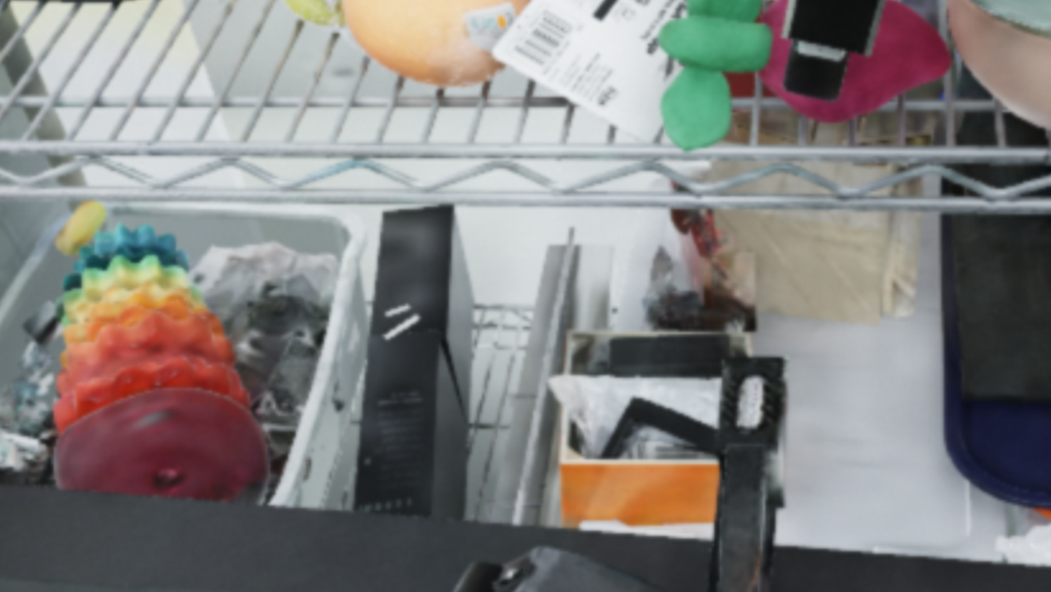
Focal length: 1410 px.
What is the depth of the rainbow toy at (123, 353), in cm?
100.7
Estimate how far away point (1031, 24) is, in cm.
49.7
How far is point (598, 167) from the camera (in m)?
1.778
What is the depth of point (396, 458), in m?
1.099
